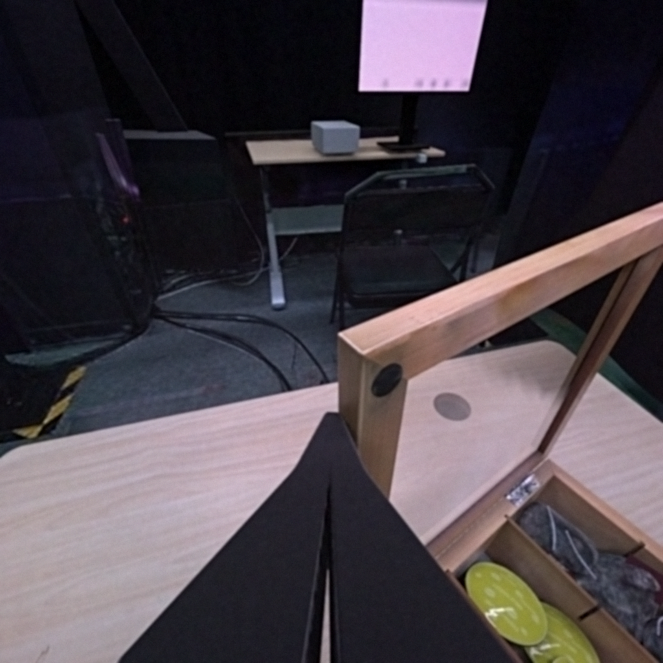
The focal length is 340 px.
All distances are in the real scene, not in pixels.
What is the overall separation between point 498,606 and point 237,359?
1.324 m

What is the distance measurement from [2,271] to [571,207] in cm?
214.7

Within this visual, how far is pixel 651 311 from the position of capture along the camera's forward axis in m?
1.085

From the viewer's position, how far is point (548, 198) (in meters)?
1.321

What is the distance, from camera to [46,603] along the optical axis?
287 millimetres

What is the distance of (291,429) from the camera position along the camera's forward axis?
1.402 feet

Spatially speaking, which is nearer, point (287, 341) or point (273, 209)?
point (287, 341)

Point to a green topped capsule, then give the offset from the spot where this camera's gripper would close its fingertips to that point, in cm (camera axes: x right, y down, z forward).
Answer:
(505, 595), offset (12.1, 15.4, 12.8)

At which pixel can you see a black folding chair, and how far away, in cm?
[382,272], 123.9 cm

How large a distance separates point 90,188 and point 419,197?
1164mm

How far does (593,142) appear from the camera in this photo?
116.6cm

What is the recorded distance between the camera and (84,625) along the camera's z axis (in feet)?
0.902

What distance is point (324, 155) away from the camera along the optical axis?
1573 mm

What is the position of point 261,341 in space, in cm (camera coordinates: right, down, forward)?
(-31.8, 4.6, 154.6)

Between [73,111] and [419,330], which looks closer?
[419,330]

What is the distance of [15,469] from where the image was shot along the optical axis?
0.382 m

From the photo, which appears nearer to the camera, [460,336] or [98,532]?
[460,336]

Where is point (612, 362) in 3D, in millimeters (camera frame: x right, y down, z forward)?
(1207, 135, 1454)

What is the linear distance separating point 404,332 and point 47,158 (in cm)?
146.9
